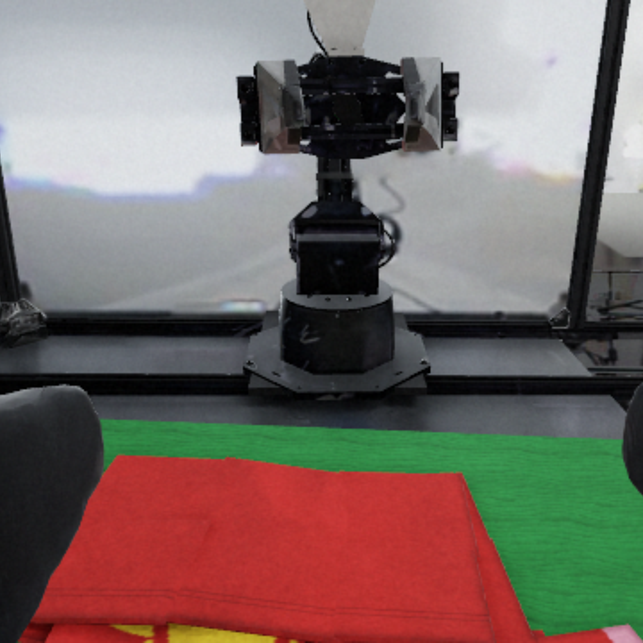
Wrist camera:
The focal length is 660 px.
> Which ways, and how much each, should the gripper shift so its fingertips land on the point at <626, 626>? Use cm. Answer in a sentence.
It needs 13.6 centimeters right, 22.0 centimeters down and 18.3 centimeters forward.
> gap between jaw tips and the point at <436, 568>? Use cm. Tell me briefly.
About 30.7 centimeters straight-line.
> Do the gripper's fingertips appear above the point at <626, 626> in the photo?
Yes.
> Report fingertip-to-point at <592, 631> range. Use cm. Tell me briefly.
30.8 centimeters away.
